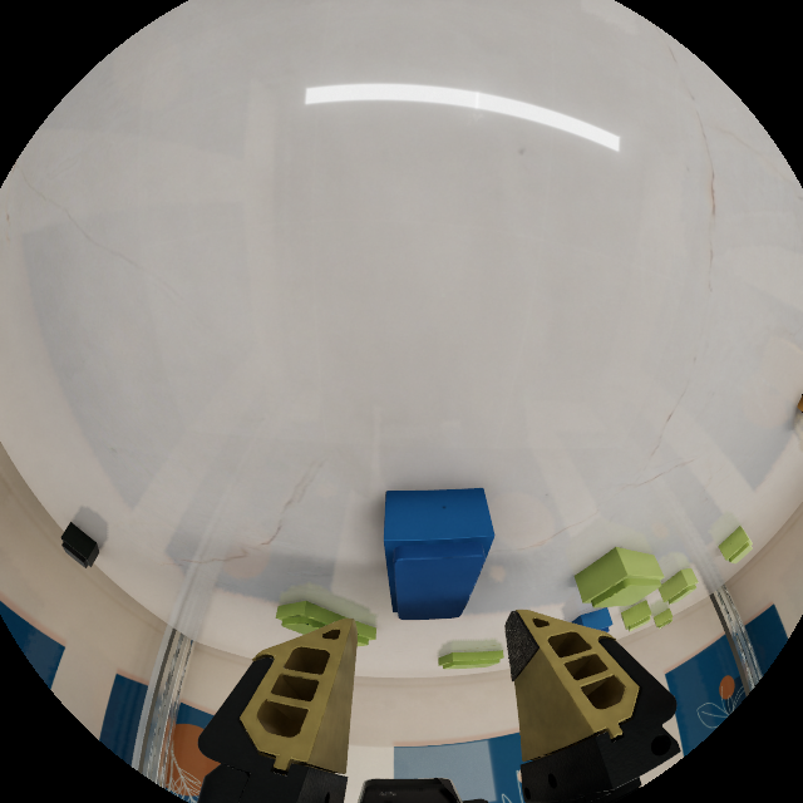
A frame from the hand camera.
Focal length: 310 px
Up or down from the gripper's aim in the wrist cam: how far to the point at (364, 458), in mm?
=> 60 millimeters up
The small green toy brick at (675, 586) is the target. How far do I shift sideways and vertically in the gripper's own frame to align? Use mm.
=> 248 millimeters right and 119 millimeters down
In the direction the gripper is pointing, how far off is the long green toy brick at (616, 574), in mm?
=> about 20 millimeters
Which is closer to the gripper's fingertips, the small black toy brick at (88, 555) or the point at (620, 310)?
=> the point at (620, 310)
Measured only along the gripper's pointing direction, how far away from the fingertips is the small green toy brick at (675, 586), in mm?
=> about 46 millimeters
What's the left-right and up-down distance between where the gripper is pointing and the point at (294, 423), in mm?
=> 42 millimeters left and 72 millimeters up
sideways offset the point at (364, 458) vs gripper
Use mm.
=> 23 millimeters left
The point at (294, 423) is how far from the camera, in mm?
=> about 84 millimeters
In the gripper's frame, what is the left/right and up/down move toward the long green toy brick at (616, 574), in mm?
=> 101 millimeters right and 19 millimeters down
